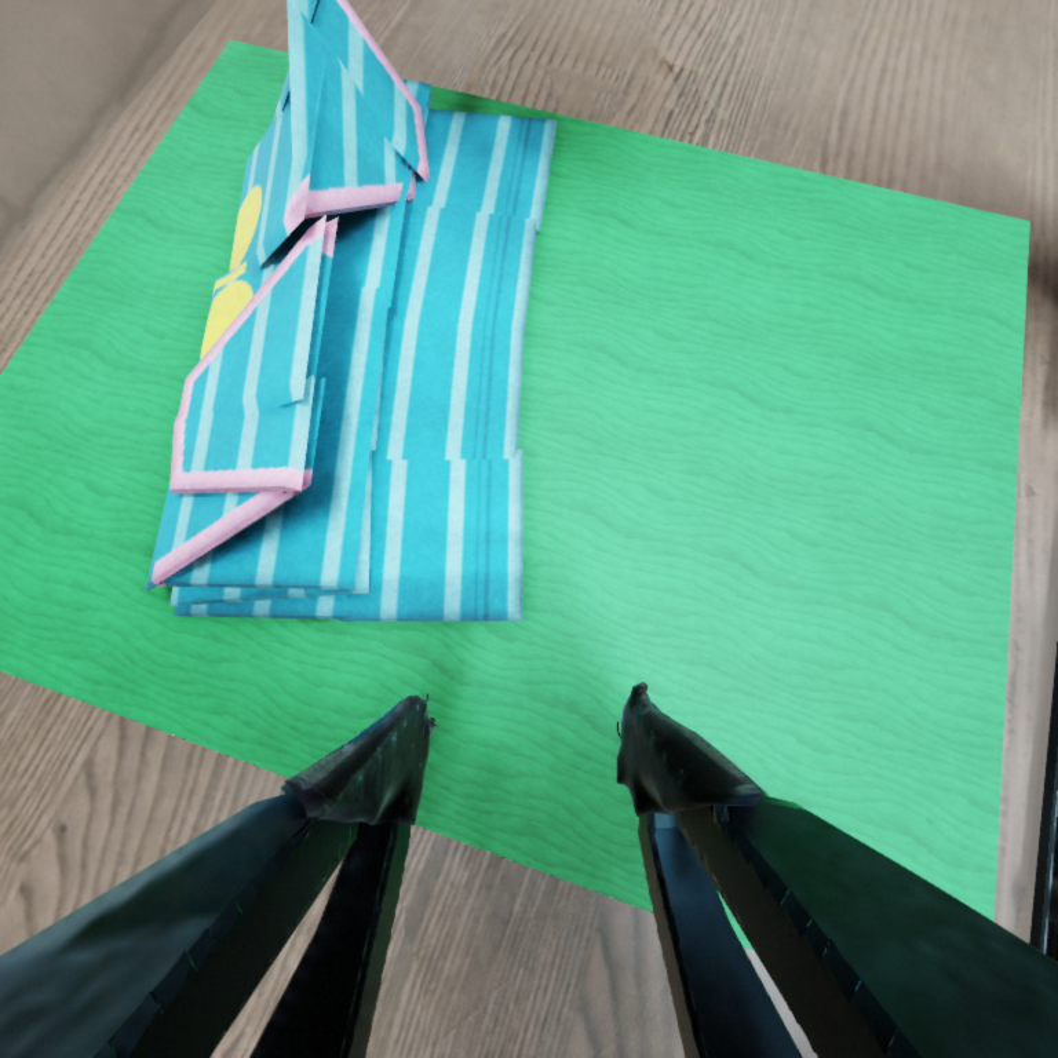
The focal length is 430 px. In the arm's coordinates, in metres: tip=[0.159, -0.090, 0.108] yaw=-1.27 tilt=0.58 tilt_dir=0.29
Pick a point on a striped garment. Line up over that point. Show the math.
Striped garment: pixel (385, 280)
Spot straight below the gripper: (526, 679)
Offset right in the picture ≈ -0.064 m
Offset up in the picture ≈ 0.183 m
Picture right, in the arm's axes = (cos(yaw), sin(yaw)) = (cos(-1.27), sin(-1.27)) = (0.296, -0.955)
Picture up, in the arm's axes = (-sin(yaw), cos(yaw)) = (0.955, 0.296)
Move = offset right * picture right + offset up * picture up = -0.064 * (0.296, -0.955) + 0.183 * (0.955, 0.296) = (0.156, 0.115) m
Goal = tip + move = (0.159, -0.090) + (0.156, 0.115) = (0.315, 0.025) m
Distance to move = sqrt(0.156^2 + 0.115^2) = 0.194 m
Lined up already (within 0.02 m)? 0.194 >= 0.02, so no
